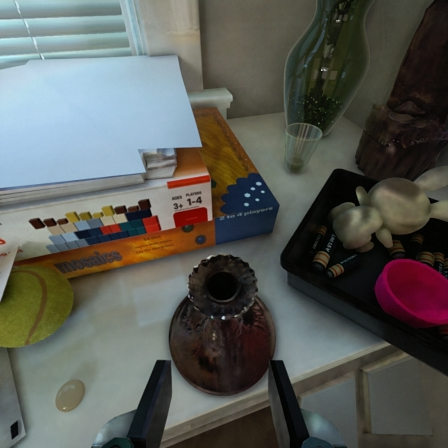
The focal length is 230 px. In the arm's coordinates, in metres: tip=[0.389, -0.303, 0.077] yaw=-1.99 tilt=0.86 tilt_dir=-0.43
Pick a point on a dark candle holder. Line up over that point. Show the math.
Dark candle holder: pixel (218, 352)
Going straight down, the gripper lands at: (220, 390)
Offset right in the picture ≈ -0.002 m
Offset up in the picture ≈ 0.023 m
Picture right, in the arm's axes = (cos(yaw), sin(yaw)) = (cos(-1.99), sin(-1.99)) = (-0.407, -0.913)
Picture up, in the arm's axes = (-sin(yaw), cos(yaw)) = (0.913, -0.407)
Move = offset right × picture right + offset up × picture up = -0.002 × (-0.407, -0.913) + 0.023 × (0.913, -0.407) = (0.022, -0.008) m
Target = tip + move = (0.389, -0.303) + (0.022, -0.008) = (0.411, -0.311) m
Distance to move = √(0.022² + (-0.008)²) = 0.023 m
Lined up before the move (within 0.02 m)? 0.023 ≥ 0.02, so no
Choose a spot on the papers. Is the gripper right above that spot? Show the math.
Papers: pixel (57, 156)
Going straight down, the gripper lands at: (220, 390)
Offset right in the picture ≈ -0.124 m
Offset up in the picture ≈ 0.133 m
Picture right, in the arm's axes = (cos(yaw), sin(yaw)) = (cos(-1.99), sin(-1.99)) = (-0.407, -0.913)
Picture up, in the arm's axes = (-sin(yaw), cos(yaw)) = (0.913, -0.407)
Move = offset right × picture right + offset up × picture up = -0.124 × (-0.407, -0.913) + 0.133 × (0.913, -0.407) = (0.172, 0.059) m
Target = tip + move = (0.389, -0.303) + (0.172, 0.059) = (0.561, -0.244) m
Distance to move = √(0.172² + 0.059²) = 0.182 m
Lined up (within 0.02 m)? 0.182 ≥ 0.02, so no
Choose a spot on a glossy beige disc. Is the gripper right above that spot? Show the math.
Glossy beige disc: pixel (64, 403)
Going straight down, the gripper lands at: (220, 390)
Offset right in the picture ≈ -0.113 m
Offset up in the picture ≈ -0.008 m
Picture right, in the arm's axes = (cos(yaw), sin(yaw)) = (cos(-1.99), sin(-1.99)) = (-0.407, -0.913)
Picture up, in the arm's axes = (-sin(yaw), cos(yaw)) = (0.913, -0.407)
Move = offset right × picture right + offset up × picture up = -0.113 × (-0.407, -0.913) + (-0.008) × (0.913, -0.407) = (0.039, 0.106) m
Target = tip + move = (0.389, -0.303) + (0.039, 0.106) = (0.428, -0.197) m
Distance to move = √(0.039² + 0.106²) = 0.113 m
Lined up (within 0.02 m)? 0.113 ≥ 0.02, so no
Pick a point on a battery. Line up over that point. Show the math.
Battery: pixel (322, 229)
Going straight down, the gripper lands at: (220, 390)
Offset right in the picture ≈ 0.120 m
Offset up in the picture ≈ 0.153 m
Picture right, in the arm's axes = (cos(yaw), sin(yaw)) = (cos(-1.99), sin(-1.99)) = (-0.407, -0.913)
Picture up, in the arm's axes = (-sin(yaw), cos(yaw)) = (0.913, -0.407)
Move = offset right × picture right + offset up × picture up = 0.120 × (-0.407, -0.913) + 0.153 × (0.913, -0.407) = (0.091, -0.172) m
Target = tip + move = (0.389, -0.303) + (0.091, -0.172) = (0.480, -0.475) m
Distance to move = √(0.091² + (-0.172)²) = 0.195 m
Lined up before the move (within 0.02 m)? 0.195 ≥ 0.02, so no
